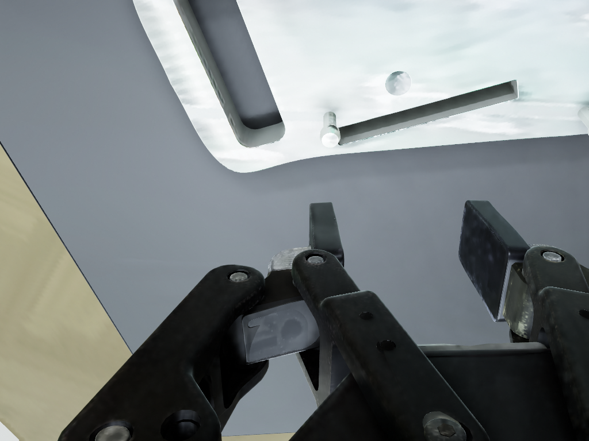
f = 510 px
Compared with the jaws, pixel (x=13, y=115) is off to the left.
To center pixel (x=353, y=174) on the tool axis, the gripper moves 0.5 centimeters right and 3.5 centimeters down.
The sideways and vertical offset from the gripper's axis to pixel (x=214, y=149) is 7.8 centimeters left and 1.1 centimeters down.
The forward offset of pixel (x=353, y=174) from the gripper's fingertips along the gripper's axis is 15.1 centimeters.
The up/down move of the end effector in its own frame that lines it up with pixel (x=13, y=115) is 0.3 centimeters up.
